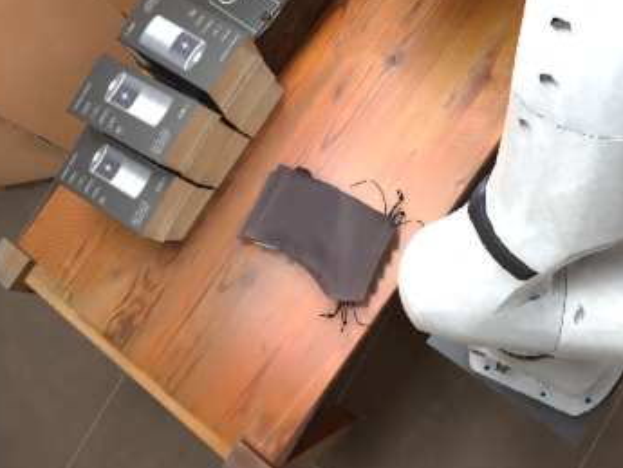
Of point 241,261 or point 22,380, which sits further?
point 22,380

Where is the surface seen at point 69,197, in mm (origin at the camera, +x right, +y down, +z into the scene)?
(-430, -64, 1008)

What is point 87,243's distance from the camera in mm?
979

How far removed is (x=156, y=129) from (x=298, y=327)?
1.165 ft

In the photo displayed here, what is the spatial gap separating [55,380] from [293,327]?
121.6 centimetres

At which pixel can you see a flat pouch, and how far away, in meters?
(275, 177), 0.892 meters

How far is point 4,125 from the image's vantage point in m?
1.47

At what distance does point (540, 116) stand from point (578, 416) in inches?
22.43

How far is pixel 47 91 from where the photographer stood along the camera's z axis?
149.2cm

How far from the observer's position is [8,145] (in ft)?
5.21

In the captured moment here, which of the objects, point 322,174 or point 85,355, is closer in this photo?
point 322,174

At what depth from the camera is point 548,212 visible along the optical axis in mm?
343

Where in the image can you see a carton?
(309, 13)

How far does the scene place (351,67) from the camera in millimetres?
927

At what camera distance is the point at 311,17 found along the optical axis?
936 millimetres

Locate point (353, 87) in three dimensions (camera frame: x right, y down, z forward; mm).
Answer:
(68, -238, 919)

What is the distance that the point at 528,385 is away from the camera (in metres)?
0.74

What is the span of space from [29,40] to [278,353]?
1.04 meters

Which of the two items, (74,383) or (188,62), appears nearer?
(188,62)
